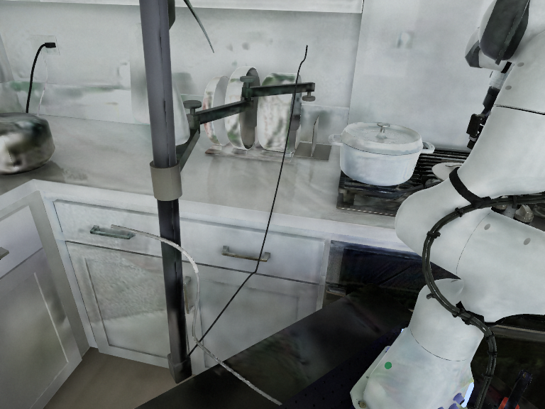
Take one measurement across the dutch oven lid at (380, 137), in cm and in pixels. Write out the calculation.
Physical size: about 23.0 cm
Edges: (342, 132), (422, 144)
Size in the image = sqrt((422 - 342)^2 + (144 - 132)^2) = 81 px
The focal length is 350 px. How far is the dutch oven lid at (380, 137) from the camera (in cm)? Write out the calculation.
Depth = focal length * physical size / size in the image = 350 * 23.0 / 81 = 99.4 cm
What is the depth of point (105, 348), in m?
1.498
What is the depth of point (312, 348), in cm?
82.0
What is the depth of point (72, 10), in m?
1.497
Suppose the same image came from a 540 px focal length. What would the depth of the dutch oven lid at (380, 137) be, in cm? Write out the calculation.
Depth = focal length * physical size / size in the image = 540 * 23.0 / 81 = 153.3 cm
